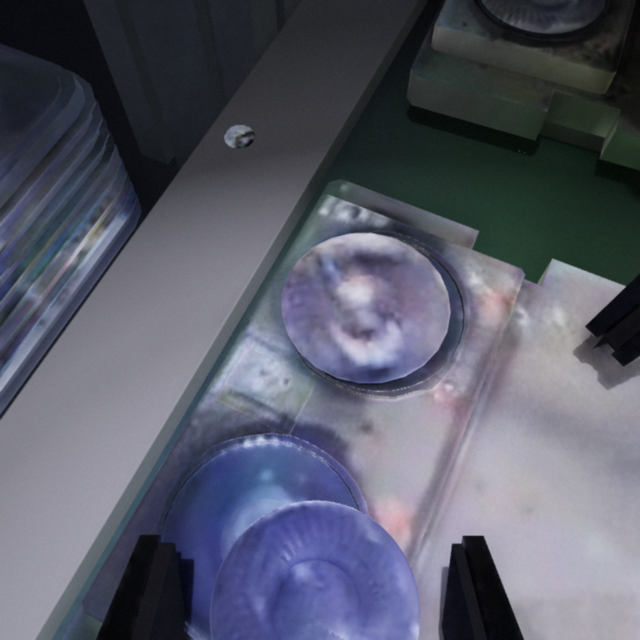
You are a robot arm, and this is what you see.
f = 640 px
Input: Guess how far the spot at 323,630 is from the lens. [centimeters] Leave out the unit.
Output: 13.3
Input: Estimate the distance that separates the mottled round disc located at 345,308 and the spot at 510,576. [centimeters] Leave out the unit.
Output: 7.6
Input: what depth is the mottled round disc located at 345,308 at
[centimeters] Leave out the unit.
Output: 16.7
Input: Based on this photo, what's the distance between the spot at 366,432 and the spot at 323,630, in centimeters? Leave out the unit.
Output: 4.5
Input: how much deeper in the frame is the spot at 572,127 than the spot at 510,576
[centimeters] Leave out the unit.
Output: 7.9
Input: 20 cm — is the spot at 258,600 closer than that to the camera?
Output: yes
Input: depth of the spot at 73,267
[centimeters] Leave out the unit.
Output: 29.2
